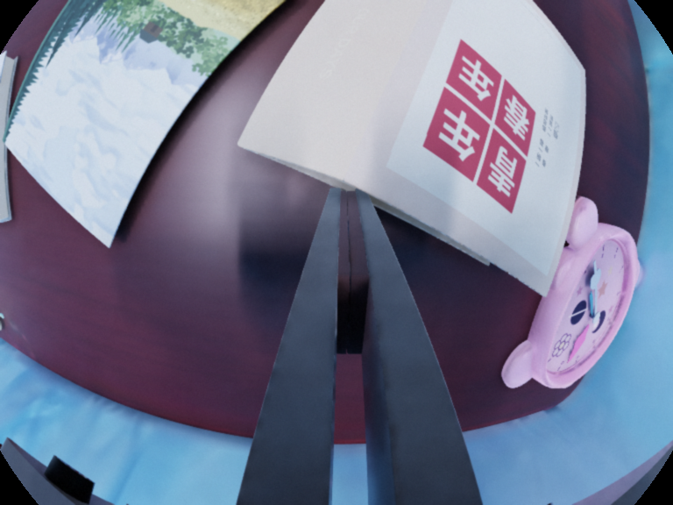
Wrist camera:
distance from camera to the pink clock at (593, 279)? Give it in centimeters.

I'd say 15.3 cm.

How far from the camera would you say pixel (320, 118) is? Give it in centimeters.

The depth is 8.2 cm.

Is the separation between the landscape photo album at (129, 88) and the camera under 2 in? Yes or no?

No.

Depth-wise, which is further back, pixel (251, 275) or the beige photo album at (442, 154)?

Pixel (251, 275).

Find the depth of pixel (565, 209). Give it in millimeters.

About 112 mm.

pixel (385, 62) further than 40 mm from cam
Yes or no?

Yes.

